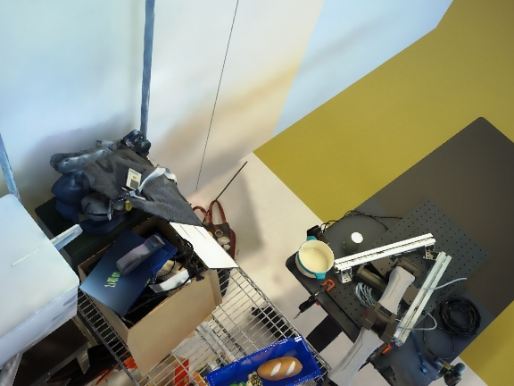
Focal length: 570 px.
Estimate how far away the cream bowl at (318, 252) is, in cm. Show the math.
Actual size ≈ 13.7 cm
Edge pixels: (304, 275), (324, 243)
Apparent size = √((324 - 304)² + (275 - 243)²) = 38 px
Distance = focal length × actual size / apparent size = 570 × 13.7 / 38 = 205.5 cm
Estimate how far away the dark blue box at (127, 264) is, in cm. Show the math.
Actual size ≈ 25.1 cm
Edge pixels: (98, 300), (152, 234)
Apparent size = √((152 - 98)² + (300 - 234)²) = 85 px
Distance = focal length × actual size / apparent size = 570 × 25.1 / 85 = 168.3 cm
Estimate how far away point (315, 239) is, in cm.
201.3
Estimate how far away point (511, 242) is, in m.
2.17
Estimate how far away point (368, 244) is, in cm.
209.5
